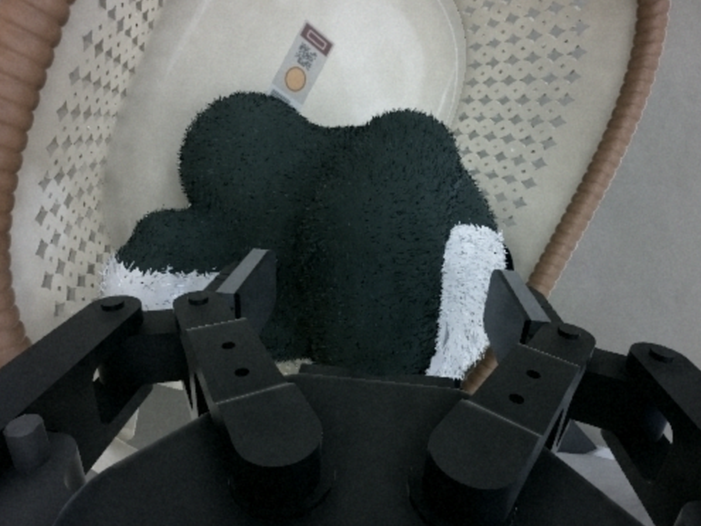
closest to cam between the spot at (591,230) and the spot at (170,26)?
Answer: spot at (170,26)
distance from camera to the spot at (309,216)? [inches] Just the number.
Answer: 6.2
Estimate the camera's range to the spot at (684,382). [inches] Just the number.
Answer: 3.4
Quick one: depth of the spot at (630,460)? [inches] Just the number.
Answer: 3.7
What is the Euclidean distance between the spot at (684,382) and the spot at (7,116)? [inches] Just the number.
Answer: 6.5
